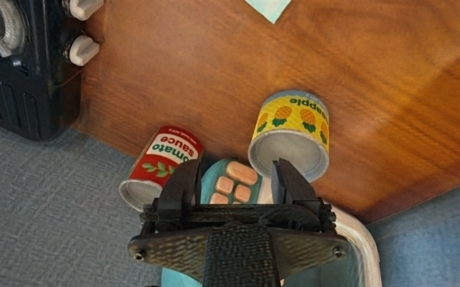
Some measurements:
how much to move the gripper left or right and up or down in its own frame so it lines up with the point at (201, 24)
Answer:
Left 2.8 cm / up 8.5 cm
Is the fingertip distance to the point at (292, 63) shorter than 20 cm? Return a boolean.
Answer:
True
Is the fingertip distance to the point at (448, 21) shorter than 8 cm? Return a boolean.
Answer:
False
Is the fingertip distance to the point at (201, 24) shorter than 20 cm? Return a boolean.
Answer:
True
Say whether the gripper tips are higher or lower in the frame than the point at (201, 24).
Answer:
Lower
